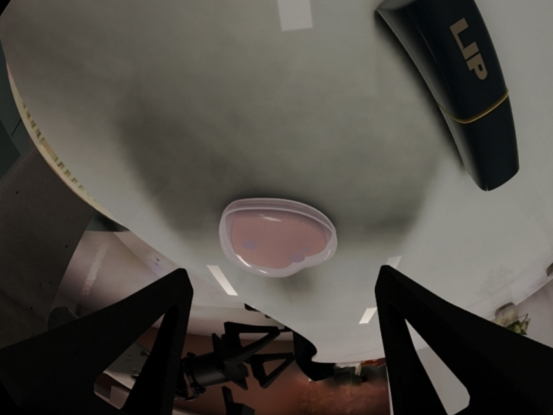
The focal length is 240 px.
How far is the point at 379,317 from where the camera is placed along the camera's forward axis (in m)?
0.08

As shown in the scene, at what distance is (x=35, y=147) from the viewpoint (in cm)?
25.4

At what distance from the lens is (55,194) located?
0.29 metres

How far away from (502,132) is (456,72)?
2.8cm

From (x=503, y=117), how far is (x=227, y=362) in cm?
35.2

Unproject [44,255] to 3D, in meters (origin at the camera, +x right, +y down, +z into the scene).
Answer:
(-0.389, 0.084, 0.259)

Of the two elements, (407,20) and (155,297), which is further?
(155,297)

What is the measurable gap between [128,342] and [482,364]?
0.267 ft

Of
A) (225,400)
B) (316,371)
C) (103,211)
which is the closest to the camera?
(103,211)

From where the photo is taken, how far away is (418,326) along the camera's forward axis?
5.1 cm

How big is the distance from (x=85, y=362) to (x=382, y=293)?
0.305 feet

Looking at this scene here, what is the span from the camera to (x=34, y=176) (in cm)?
24.7

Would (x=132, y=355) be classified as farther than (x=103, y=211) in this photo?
Yes

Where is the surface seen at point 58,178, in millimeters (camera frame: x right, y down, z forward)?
(-392, -46, 300)

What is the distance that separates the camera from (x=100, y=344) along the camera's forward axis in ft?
0.13

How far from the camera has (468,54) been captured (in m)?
0.03

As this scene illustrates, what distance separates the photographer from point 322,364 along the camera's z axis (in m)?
1.52
